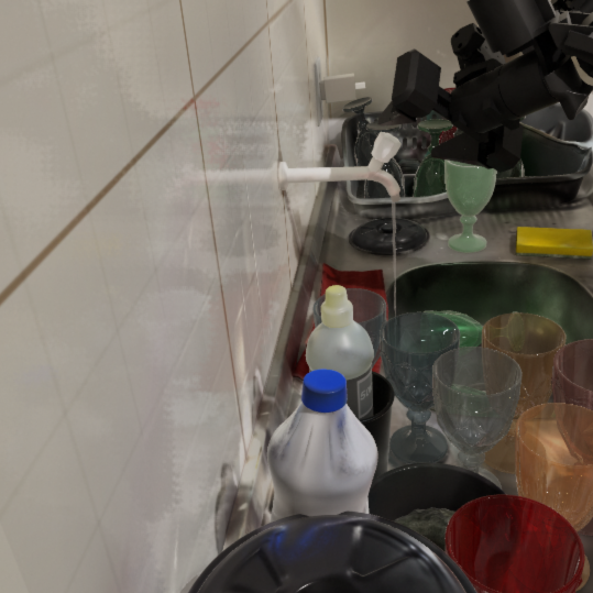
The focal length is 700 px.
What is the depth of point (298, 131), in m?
1.084
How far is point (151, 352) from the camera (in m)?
0.435
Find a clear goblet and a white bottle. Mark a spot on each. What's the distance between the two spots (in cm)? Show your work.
Clear goblet: at (494, 382), depth ≈ 68.3 cm
White bottle: at (300, 453), depth ≈ 46.8 cm
Offset in the image plane ≈ 19.1 cm
Depth offset = 68.3 − 46.8 = 21.5 cm
Distance = √(offset in the image plane² + depth offset²) = √(19.1² + 21.5²) = 28.8 cm
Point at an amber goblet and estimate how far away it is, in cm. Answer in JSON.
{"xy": [573, 443], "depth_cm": 60.5}
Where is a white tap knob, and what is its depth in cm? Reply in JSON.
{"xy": [392, 145], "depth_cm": 86.6}
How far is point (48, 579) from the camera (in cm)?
30.7
